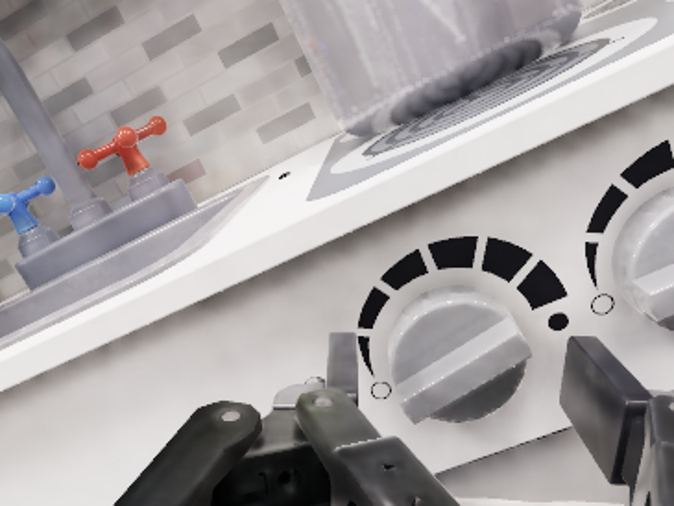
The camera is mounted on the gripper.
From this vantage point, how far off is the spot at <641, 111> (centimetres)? 16
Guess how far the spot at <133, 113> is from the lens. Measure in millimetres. 432
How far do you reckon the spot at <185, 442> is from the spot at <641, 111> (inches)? 6
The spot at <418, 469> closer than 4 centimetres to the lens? No
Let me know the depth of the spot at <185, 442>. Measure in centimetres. 10
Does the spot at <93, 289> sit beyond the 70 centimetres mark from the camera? No
